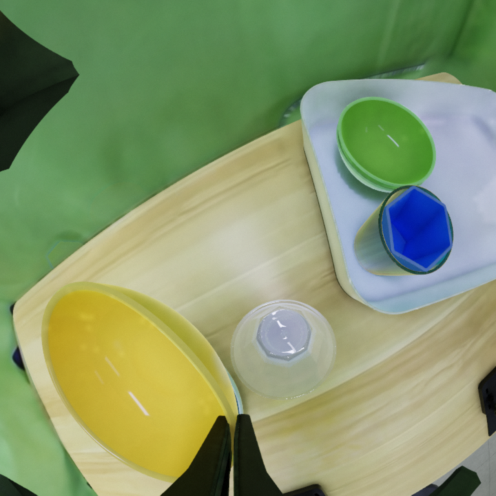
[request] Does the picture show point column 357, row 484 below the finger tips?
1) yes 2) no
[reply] 1) yes
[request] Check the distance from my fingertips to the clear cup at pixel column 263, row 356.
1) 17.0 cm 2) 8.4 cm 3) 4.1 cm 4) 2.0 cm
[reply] 1) 17.0 cm
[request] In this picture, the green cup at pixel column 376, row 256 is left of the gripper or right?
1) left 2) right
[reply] 2) right
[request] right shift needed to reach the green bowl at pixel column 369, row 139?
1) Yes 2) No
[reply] 1) Yes
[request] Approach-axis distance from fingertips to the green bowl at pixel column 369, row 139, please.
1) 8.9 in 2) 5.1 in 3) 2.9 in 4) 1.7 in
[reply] 1) 8.9 in
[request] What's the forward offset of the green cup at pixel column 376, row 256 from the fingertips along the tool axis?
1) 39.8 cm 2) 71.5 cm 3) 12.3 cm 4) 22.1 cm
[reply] 3) 12.3 cm
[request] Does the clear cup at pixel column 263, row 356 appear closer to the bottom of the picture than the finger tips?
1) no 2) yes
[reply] 1) no
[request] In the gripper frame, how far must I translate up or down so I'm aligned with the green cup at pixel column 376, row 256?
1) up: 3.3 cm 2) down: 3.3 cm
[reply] 1) up: 3.3 cm
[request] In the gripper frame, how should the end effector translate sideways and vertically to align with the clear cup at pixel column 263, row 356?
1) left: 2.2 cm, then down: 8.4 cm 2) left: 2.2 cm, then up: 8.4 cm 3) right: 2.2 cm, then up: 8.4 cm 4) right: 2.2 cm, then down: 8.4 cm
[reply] 4) right: 2.2 cm, then down: 8.4 cm
